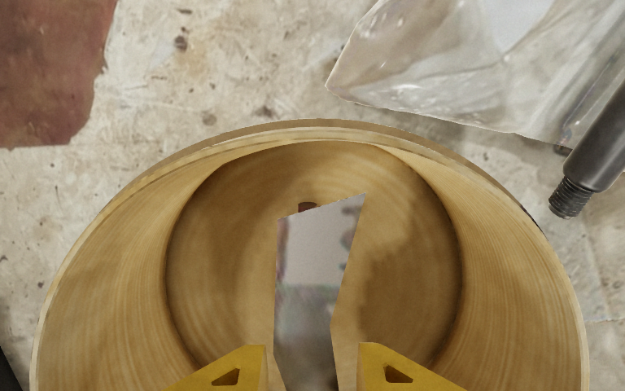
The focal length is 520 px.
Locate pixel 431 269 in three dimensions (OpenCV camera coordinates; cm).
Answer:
(5.3, 3.3, 23.0)

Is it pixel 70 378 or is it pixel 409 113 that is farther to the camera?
pixel 409 113

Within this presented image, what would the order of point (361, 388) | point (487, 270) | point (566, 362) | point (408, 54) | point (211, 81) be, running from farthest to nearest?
point (211, 81) → point (487, 270) → point (408, 54) → point (566, 362) → point (361, 388)

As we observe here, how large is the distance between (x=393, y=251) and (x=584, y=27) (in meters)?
0.113

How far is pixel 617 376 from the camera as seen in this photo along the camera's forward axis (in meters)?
0.246

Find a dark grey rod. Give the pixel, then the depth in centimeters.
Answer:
(589, 172), 17.8 centimeters

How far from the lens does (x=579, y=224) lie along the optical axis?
0.765ft

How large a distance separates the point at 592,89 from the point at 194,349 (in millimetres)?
199

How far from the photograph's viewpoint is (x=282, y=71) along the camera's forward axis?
221 millimetres

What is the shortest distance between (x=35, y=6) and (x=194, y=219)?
110 millimetres

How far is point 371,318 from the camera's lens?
0.234 m

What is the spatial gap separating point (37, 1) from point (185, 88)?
0.070 m

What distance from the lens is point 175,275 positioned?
23.0 centimetres

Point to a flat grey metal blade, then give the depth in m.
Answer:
(303, 322), 0.103 m

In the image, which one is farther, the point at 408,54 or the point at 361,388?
the point at 408,54

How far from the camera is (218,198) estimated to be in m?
0.224

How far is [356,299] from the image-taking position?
232 mm

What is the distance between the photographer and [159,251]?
21.5 cm

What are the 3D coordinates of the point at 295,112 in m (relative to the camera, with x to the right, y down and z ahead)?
(-0.007, -0.036, 0.224)
